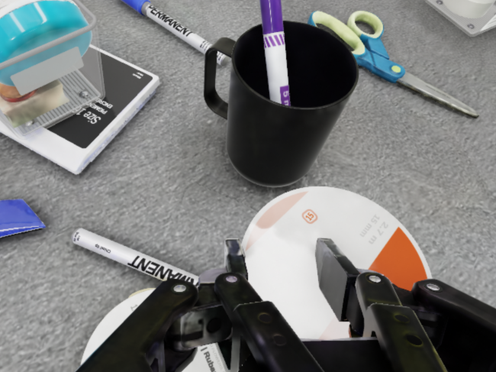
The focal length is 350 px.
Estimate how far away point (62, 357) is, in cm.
23.1
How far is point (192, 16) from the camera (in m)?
0.403
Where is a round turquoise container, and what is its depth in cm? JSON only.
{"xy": [24, 27], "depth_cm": 21.4}
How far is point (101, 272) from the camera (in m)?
0.260
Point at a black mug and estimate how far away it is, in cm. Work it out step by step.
Position in the image: (264, 144)
Edges: (204, 60), (331, 130)
Span in pixels = √((331 - 204)² + (130 - 60)²) = 145 px
Physical span ≈ 11.0 cm
Depth = focal length × physical span / span in pixels = 350 × 11.0 / 145 = 26.6 cm
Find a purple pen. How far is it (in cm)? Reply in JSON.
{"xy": [272, 62], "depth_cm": 23.7}
